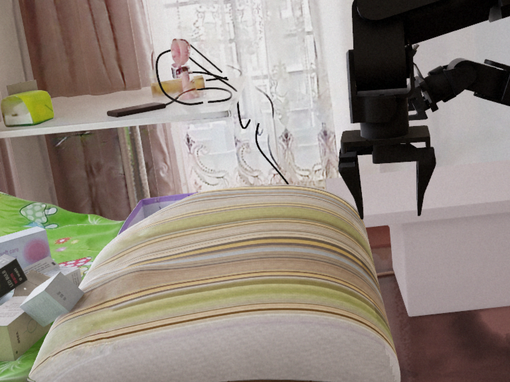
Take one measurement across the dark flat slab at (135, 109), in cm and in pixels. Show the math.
Actual span ≈ 16.5 cm
Edge pixels: (107, 115), (165, 104)
Span in the image = √((165 − 107)² + (115 − 104)²) = 59 px
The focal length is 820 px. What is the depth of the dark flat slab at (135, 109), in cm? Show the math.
Distance = focal length × actual span / span in the image = 820 × 16.5 / 59 = 229.3 cm
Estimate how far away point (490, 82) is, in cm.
164.3
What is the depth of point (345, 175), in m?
0.940
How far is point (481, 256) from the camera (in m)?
2.461
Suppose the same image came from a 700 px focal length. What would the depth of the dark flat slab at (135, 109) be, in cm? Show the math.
Distance = focal length × actual span / span in the image = 700 × 16.5 / 59 = 195.8 cm
